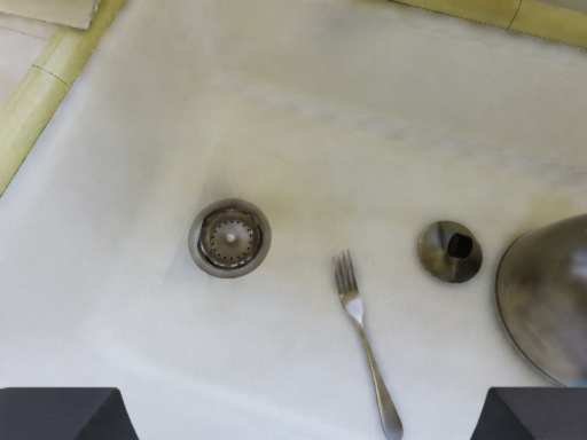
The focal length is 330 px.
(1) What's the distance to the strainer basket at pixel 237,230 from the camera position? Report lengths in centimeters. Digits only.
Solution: 43.5
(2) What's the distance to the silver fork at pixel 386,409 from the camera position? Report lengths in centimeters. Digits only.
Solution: 35.3
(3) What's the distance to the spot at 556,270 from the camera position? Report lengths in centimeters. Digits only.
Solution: 31.5
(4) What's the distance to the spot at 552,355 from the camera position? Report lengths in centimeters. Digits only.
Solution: 32.7
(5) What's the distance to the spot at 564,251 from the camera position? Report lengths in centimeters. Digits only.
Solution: 31.8
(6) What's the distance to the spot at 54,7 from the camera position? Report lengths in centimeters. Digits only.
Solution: 29.1
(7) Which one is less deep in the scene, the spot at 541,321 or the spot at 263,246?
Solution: spot at 541,321
